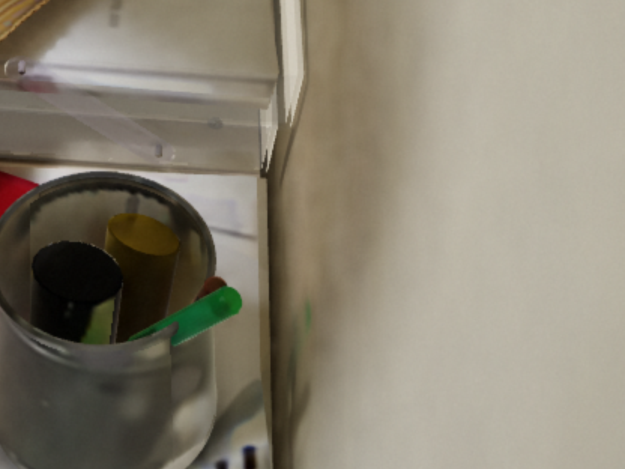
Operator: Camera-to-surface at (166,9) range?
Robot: 72 cm
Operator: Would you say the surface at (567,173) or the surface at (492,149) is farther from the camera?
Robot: The surface at (492,149)
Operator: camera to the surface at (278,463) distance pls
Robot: 70 cm
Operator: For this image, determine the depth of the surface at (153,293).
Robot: 61 cm
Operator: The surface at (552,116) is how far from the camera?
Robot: 34 cm
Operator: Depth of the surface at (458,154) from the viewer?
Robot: 41 cm
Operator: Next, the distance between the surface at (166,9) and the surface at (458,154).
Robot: 33 cm
